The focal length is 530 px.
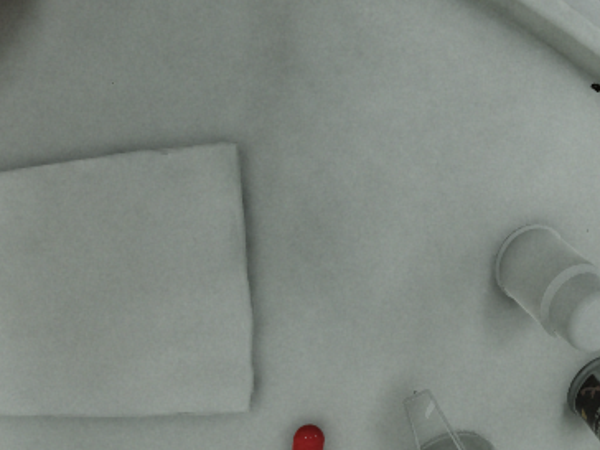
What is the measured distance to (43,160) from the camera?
22.8cm

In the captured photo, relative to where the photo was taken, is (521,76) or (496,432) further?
(496,432)

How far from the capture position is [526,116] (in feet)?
0.768

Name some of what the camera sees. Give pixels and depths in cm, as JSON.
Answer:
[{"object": "white salt shaker", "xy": [533, 249], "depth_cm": 23.0}, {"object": "red handled utensil", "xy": [304, 444], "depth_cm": 26.9}]

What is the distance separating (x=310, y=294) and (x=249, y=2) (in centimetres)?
13.8

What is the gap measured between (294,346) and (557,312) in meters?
0.130

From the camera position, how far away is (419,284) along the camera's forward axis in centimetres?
25.7

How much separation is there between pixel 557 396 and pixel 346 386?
133mm

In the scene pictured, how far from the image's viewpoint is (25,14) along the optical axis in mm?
208

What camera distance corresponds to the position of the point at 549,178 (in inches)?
9.59

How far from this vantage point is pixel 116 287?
24.5 cm

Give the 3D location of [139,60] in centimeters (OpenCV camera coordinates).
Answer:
(-6.9, -7.3, 21.9)

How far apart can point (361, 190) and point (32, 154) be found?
155 mm

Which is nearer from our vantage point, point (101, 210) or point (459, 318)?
point (101, 210)

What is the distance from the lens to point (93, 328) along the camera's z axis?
251 millimetres

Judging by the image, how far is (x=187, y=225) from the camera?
23.8cm

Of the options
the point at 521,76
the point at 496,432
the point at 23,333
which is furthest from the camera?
the point at 496,432

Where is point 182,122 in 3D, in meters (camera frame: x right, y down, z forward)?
(-0.051, -0.046, 0.228)
